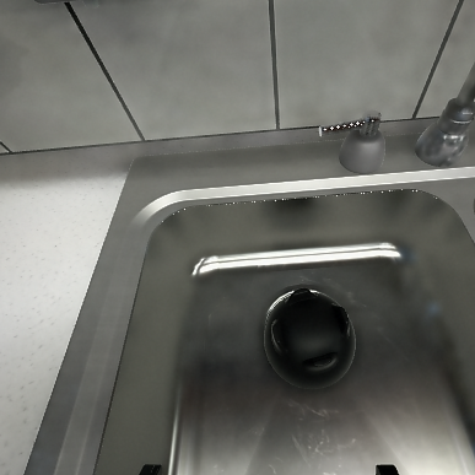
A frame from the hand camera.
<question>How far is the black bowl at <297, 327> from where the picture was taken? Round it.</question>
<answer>The camera is 32 cm from the black bowl at <297, 327>.</answer>
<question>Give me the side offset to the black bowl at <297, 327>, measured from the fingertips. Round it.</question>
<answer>Probably 3 cm right.</answer>
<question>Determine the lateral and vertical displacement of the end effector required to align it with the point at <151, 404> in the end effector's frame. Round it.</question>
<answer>The sideways and vertical offset from the gripper's axis to the point at <151, 404> is 13 cm left and 9 cm down.</answer>
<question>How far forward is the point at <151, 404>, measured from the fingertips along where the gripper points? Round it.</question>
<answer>About 16 cm, forward only.</answer>
